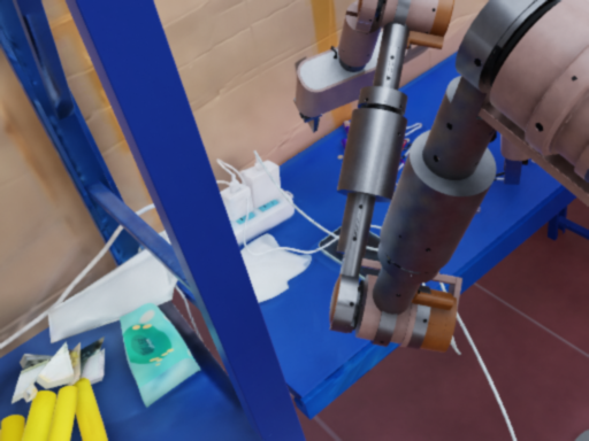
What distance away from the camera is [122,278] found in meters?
1.029

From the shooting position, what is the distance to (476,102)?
1.475 ft

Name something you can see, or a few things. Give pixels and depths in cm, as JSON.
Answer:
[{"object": "green tissue pack", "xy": [165, 349], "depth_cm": 92.6}, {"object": "yellow cylinder", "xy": [40, 410], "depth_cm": 87.9}, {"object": "crumpled packaging", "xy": [48, 368], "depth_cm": 91.1}]

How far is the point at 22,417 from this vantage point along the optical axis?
91.5cm

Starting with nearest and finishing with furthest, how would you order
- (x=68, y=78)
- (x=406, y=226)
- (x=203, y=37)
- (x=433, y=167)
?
(x=433, y=167) → (x=406, y=226) → (x=68, y=78) → (x=203, y=37)

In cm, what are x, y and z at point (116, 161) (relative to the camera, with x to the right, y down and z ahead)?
(-25.8, -8.6, 101.4)

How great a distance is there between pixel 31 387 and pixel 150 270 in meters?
0.231

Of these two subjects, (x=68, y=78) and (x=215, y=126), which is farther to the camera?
(x=215, y=126)

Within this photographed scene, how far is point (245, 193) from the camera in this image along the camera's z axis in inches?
42.11

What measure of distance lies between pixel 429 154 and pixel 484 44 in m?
0.124

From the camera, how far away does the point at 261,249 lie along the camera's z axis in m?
1.071

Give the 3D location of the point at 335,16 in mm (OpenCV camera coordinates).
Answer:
(68, -340, 1161)

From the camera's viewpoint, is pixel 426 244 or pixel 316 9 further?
pixel 316 9

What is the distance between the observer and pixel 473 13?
4.520 ft

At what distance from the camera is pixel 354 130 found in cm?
72.5

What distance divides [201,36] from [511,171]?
0.496m

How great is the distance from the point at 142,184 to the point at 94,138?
0.120 meters

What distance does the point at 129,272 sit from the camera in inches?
40.69
